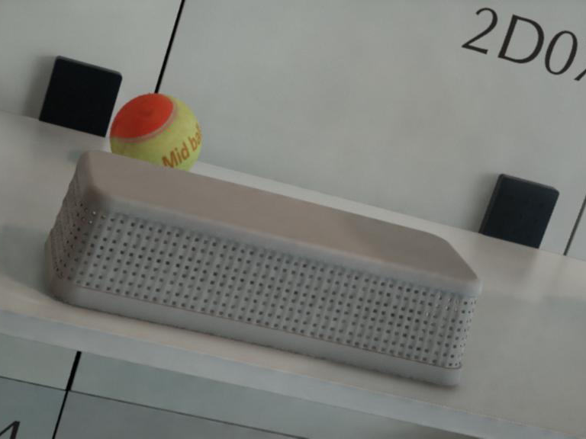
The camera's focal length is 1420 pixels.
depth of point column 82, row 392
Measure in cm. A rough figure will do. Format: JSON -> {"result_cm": 119}
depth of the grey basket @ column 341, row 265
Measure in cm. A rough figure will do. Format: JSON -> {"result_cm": 78}
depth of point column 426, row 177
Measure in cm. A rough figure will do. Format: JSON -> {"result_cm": 118}
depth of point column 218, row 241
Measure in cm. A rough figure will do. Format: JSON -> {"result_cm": 76}
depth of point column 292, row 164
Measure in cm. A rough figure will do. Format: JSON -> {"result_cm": 115}
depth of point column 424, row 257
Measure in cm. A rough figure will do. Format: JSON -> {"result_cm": 82}
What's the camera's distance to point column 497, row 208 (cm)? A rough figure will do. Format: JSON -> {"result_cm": 119}
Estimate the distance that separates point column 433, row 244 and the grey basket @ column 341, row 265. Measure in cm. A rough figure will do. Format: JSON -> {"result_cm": 10}
